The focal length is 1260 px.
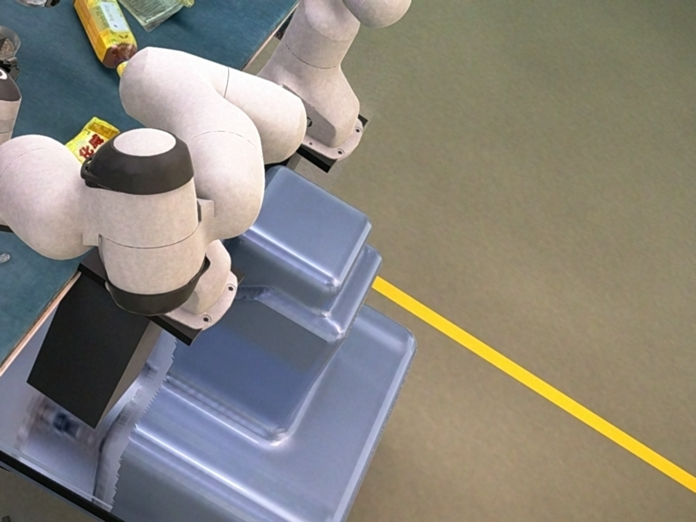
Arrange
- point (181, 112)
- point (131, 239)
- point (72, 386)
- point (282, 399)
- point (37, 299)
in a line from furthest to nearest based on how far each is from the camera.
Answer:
point (282, 399)
point (72, 386)
point (37, 299)
point (181, 112)
point (131, 239)

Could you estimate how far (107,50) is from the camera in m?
2.118

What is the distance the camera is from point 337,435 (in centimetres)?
232.9

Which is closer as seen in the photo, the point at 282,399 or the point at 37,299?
the point at 37,299

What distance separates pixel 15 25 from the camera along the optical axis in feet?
6.992

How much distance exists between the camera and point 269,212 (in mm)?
2061

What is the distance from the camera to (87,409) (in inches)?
82.13

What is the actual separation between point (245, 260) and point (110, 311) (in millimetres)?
247

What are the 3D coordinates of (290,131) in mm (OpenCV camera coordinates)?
(-77, -173, 1675)

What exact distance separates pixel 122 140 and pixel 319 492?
41.45 inches

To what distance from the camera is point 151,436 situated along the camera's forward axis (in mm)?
2153

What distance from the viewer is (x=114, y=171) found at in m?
1.336

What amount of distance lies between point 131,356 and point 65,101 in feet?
1.462

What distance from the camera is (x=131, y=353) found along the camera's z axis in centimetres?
195.5

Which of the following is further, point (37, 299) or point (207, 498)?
point (207, 498)

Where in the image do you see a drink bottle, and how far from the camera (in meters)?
[99,31], 2.130 meters

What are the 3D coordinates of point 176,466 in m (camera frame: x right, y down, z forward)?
(-0.293, 0.351, 2.148)

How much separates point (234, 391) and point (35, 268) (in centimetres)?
51.9
